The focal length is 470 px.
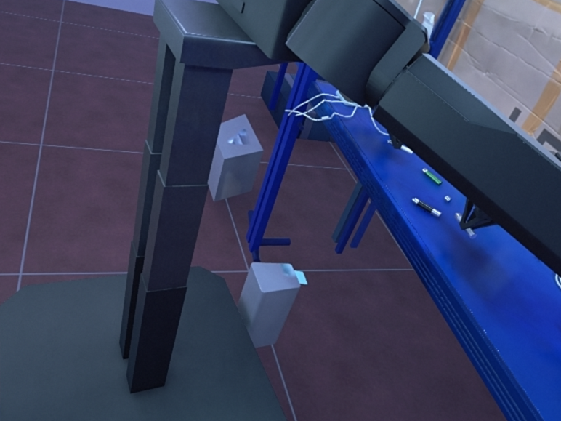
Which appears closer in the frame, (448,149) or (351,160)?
(448,149)

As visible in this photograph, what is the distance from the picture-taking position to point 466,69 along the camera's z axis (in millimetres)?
1376

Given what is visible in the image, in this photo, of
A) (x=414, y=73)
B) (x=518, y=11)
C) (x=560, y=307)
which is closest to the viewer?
(x=414, y=73)

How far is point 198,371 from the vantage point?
1.176 meters

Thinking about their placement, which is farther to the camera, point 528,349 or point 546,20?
point 546,20

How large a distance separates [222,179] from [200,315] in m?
0.778

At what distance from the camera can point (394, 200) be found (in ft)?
3.266

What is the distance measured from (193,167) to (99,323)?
0.668 m

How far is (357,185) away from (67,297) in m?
1.126

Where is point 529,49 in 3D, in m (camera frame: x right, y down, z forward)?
(0.610, -0.396, 1.176)

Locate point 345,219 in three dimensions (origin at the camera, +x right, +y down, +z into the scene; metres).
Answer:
(0.267, 0.036, 1.952)

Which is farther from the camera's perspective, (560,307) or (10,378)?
(10,378)

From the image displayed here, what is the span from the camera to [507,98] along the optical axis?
1.241 m

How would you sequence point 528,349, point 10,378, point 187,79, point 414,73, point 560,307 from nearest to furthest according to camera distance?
point 414,73 → point 187,79 → point 528,349 → point 560,307 → point 10,378

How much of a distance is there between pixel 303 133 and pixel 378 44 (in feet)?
7.800

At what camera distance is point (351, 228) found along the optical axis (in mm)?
1897

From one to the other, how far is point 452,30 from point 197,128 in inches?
42.43

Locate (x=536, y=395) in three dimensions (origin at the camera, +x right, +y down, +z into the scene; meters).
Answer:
(0.362, 0.261, 0.674)

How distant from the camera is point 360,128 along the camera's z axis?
123.8 centimetres

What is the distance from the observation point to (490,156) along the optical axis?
484mm

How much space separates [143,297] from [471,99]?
680mm

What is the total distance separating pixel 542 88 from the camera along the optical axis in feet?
3.766

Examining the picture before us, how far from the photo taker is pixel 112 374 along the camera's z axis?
1.106 m
